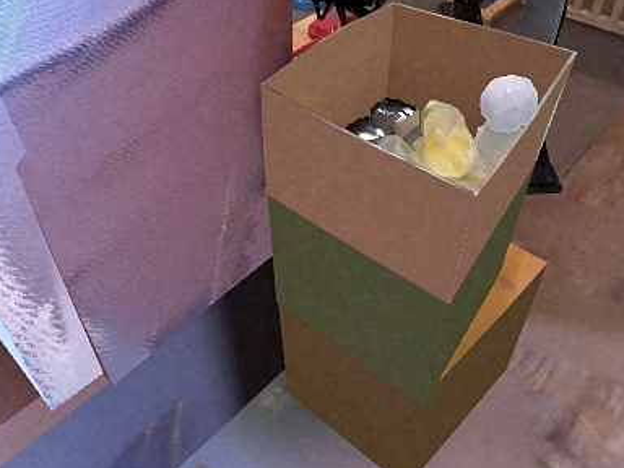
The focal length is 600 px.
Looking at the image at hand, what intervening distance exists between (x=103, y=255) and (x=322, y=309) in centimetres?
34.6

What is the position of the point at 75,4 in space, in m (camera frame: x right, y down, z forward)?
(-0.197, -0.193, 0.487)

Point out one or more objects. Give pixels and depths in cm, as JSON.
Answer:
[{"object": "green cardboard box", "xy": [385, 293], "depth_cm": 75.6}]

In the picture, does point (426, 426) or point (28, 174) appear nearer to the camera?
point (28, 174)

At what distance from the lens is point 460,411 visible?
1142mm

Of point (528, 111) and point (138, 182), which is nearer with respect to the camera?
point (138, 182)

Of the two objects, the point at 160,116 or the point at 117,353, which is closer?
the point at 160,116

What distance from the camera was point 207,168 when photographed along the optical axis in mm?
715

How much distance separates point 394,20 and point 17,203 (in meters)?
0.54

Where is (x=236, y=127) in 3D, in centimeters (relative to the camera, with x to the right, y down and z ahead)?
(-8.8, -12.8, 71.2)

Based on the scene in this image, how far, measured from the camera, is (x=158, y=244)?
2.384 ft

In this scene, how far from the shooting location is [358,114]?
0.88m

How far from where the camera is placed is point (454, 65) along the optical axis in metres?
0.81

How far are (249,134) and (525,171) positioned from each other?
0.36m

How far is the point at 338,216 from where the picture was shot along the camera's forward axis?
0.72m

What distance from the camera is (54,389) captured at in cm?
74.2

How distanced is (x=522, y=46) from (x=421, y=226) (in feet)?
0.93

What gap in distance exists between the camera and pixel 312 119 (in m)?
0.65
